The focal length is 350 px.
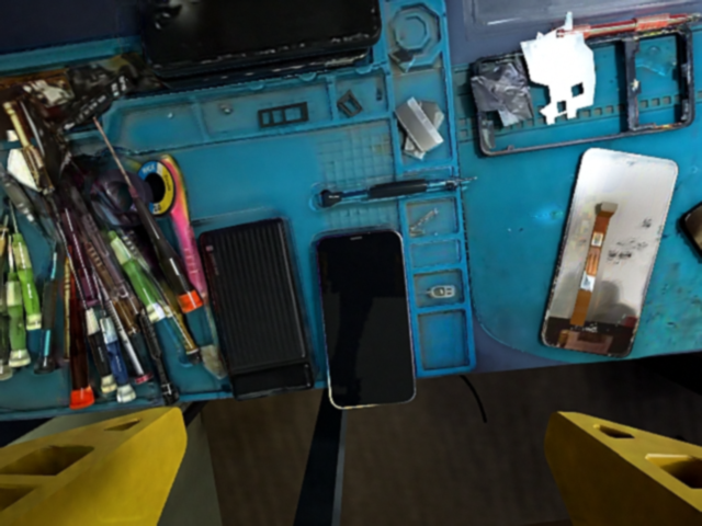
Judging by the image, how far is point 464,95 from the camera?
263 mm

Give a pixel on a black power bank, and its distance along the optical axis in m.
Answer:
(280, 342), 0.261 m

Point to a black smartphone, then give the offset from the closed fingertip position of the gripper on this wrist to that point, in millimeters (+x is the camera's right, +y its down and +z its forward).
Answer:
[369, 333], offset (12, 14, 184)

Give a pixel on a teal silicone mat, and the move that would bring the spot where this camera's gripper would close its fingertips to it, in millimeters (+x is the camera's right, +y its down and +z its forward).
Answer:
(504, 197), offset (116, -93, 179)

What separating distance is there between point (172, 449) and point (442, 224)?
0.765ft

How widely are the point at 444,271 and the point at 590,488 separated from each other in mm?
209

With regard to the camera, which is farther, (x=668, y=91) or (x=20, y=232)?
(x=20, y=232)

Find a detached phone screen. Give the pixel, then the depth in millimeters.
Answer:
(603, 232), 267 millimeters

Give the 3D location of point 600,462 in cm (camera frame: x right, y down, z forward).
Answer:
(5.1, 4.1, 7.1)

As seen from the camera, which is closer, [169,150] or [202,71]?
[202,71]

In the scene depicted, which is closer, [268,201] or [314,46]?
[314,46]

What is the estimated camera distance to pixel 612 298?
273mm

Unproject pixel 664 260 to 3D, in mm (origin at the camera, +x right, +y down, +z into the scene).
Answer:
(245, -2, 272)

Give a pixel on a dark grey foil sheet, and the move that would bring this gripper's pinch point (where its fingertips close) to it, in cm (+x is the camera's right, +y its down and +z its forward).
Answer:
(507, 88), offset (11.3, -17.1, 16.6)

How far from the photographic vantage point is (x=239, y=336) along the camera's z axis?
26.1cm

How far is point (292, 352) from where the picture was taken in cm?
26.1

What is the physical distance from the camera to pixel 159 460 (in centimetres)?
8.3

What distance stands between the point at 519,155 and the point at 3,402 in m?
0.476

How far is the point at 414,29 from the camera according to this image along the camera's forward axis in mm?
259

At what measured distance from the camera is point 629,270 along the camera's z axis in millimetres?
270

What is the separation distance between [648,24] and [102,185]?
41.3 centimetres

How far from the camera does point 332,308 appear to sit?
274mm
